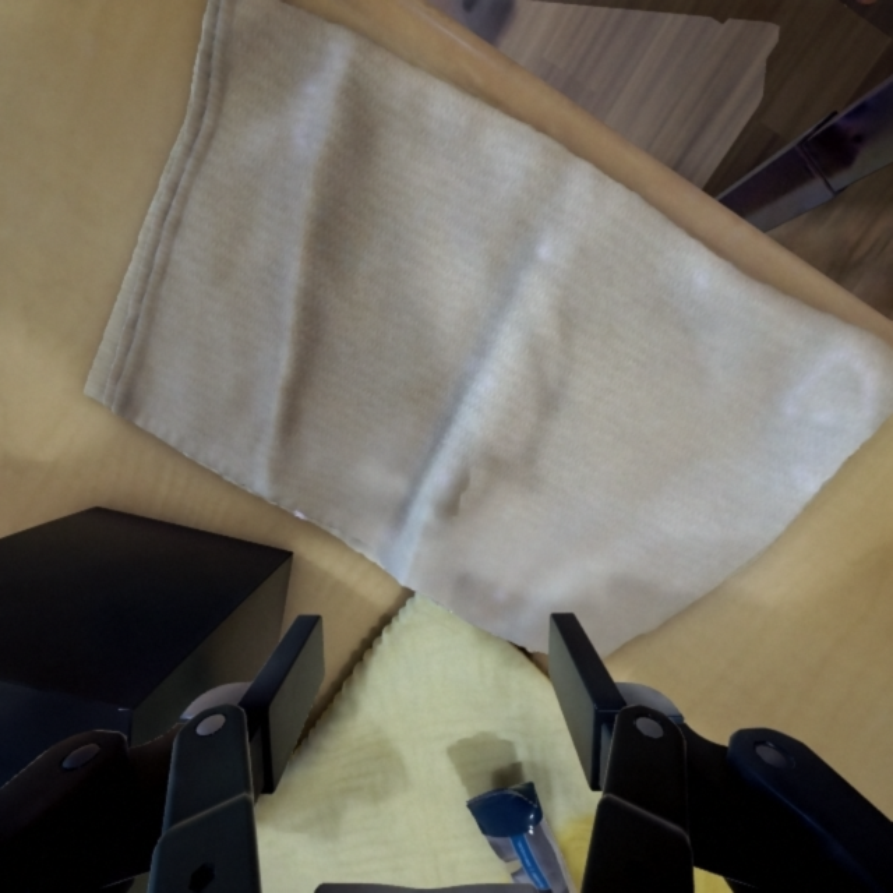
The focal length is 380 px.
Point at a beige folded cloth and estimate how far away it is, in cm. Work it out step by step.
Pixel: (299, 256)
Opposite edges: (163, 174), (777, 540)
Size in pixels = √((777 - 163)² + (540 - 174)²) = 715 px
True size ≈ 34.3 cm
Depth = focal length × true size / size in pixels = 380 × 34.3 / 715 = 18.2 cm
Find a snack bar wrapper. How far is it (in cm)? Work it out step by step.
Pixel: (516, 835)
Opposite edges: (497, 856), (552, 834)
Size in pixels = √((552 - 497)² + (856 - 834)²) = 59 px
True size ≈ 3.4 cm
Depth = focal length × true size / size in pixels = 380 × 3.4 / 59 = 21.9 cm
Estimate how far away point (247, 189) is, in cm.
18.1
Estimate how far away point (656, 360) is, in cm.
18.3
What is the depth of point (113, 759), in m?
0.066
